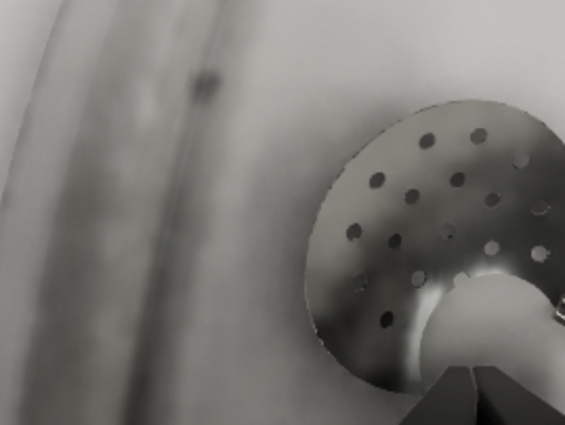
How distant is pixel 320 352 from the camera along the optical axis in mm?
114

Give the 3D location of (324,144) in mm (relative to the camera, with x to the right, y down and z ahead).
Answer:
(8, -13, 119)

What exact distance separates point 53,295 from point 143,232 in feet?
0.070

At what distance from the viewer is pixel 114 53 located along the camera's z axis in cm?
10.9

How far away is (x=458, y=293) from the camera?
0.111 meters

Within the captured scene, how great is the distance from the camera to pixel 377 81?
11.9 centimetres

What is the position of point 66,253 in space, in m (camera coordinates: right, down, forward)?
(-0.037, 0.007, 0.106)

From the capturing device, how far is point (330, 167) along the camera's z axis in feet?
0.388

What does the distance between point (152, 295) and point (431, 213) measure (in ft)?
0.180

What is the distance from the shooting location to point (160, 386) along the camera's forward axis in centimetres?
11.9

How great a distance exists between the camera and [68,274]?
4.16 inches

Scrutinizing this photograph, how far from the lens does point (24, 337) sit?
0.336 ft

